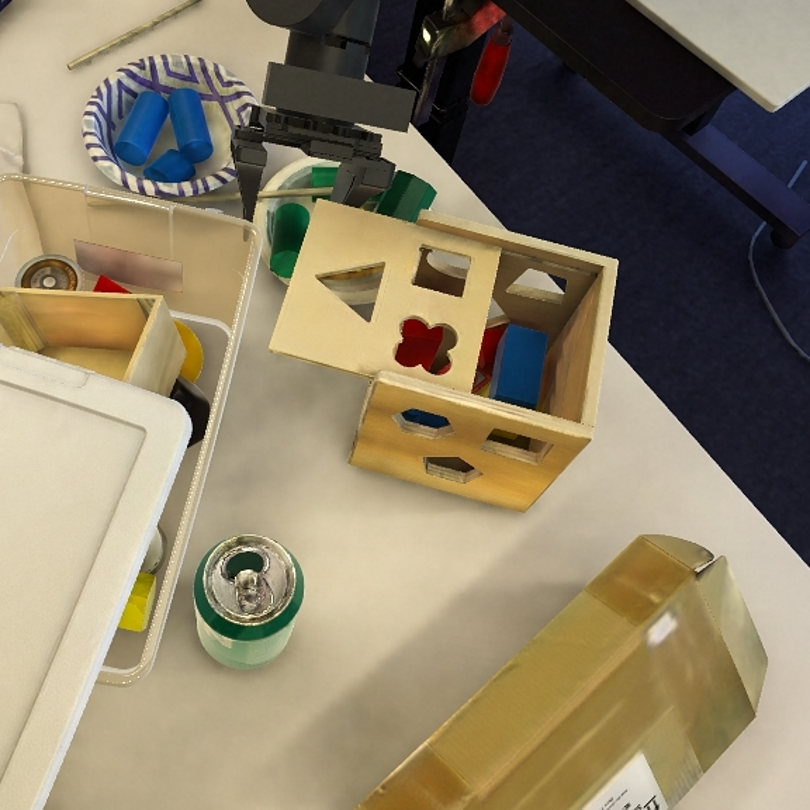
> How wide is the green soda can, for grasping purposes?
6.3 centimetres.
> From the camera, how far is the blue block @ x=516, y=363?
66.4 centimetres.
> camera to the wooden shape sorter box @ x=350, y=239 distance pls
63.1 centimetres.
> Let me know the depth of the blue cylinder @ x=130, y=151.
78.7 centimetres.
